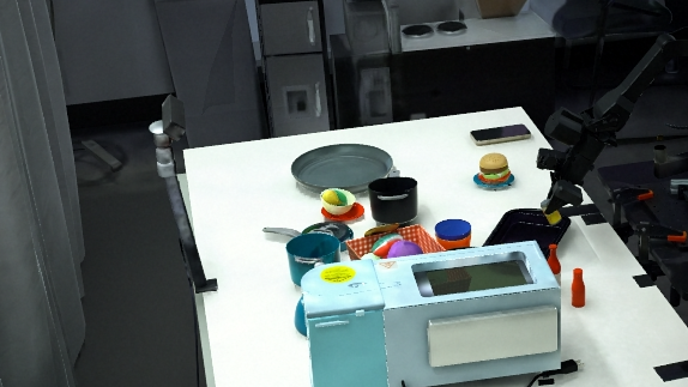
the light blue toaster oven located at [354, 302] overall length - 1.5 feet
the light blue toaster oven located at [354, 302] measured width - 0.8 feet
viewer distance to the small cream bowl located at [350, 195] - 10.0 feet
the black pot located at [399, 199] or the light blue toaster oven located at [354, 302] farther away - The black pot
the black phone z-depth - 11.0 feet
